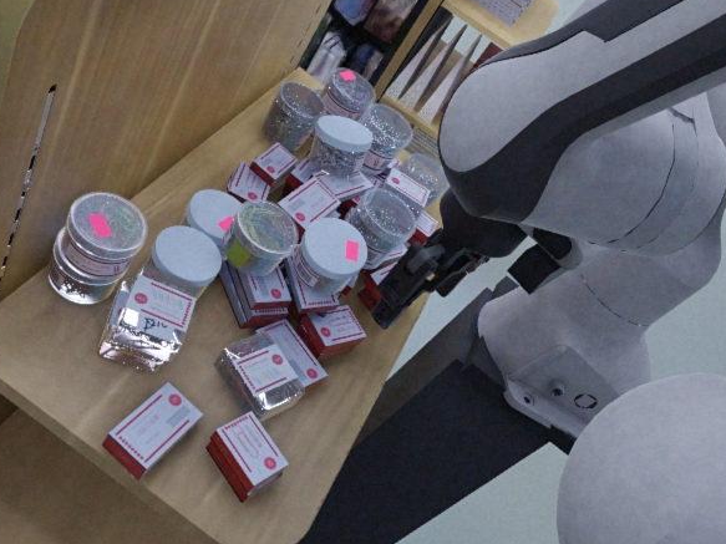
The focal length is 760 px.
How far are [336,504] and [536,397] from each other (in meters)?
0.372

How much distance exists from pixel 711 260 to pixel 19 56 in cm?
60.0

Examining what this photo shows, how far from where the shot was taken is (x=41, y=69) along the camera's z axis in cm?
41.4

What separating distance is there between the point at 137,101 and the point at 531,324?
1.474 ft

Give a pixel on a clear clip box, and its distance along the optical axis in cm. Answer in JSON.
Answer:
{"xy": [153, 350], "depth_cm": 58.1}

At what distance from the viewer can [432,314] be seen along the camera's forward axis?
2358mm

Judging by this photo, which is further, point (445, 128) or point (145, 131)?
point (145, 131)

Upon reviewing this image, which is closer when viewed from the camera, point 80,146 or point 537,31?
point 80,146

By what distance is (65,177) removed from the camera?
1.781 feet

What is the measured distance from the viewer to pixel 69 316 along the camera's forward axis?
0.605 meters

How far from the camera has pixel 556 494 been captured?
212.7cm

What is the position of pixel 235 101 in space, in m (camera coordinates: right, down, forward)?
(-0.142, -0.190, 0.837)

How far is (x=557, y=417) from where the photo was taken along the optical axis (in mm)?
809

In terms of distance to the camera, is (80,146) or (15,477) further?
(15,477)

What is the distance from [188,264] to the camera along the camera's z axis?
645 mm

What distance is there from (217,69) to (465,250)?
288 mm

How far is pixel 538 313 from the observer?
78.6 cm

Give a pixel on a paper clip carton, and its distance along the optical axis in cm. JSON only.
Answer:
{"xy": [264, 463], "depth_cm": 58.4}

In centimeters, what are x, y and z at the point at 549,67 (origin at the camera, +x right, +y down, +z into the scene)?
(9.6, -10.5, 38.9)
